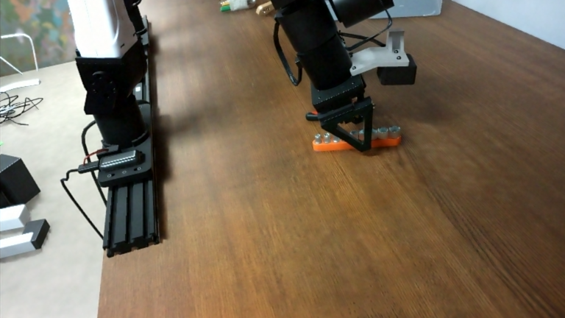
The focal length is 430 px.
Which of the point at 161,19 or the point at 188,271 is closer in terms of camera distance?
the point at 188,271

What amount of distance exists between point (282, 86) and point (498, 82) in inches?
14.43

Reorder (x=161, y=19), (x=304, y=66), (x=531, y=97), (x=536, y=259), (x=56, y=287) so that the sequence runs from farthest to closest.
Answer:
1. (x=56, y=287)
2. (x=161, y=19)
3. (x=531, y=97)
4. (x=304, y=66)
5. (x=536, y=259)

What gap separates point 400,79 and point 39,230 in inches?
61.51

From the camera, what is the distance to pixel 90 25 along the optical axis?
0.503 metres

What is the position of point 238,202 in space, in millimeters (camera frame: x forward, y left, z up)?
(542, 56, -56)

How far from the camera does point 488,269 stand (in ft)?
1.372

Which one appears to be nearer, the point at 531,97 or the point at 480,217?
the point at 480,217

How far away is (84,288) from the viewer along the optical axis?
1.414 m

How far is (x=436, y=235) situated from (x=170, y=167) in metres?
0.375

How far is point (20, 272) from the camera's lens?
1.508 meters

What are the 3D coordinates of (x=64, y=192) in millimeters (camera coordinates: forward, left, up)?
(1861, 952, -146)

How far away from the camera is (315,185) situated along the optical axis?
55.0cm

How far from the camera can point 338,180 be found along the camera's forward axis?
55.3 cm

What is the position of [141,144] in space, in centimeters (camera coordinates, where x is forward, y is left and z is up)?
(61.1, 20.2, 2.1)

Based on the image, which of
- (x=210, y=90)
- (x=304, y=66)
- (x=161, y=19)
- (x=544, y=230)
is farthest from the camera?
(x=161, y=19)

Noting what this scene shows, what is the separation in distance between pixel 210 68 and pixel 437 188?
21.76 inches

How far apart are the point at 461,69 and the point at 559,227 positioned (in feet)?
1.259

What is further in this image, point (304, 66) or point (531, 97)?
point (531, 97)

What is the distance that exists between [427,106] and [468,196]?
212 mm

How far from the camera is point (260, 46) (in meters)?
0.958

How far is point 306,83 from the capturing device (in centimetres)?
78.5

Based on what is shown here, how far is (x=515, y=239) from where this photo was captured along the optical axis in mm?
443
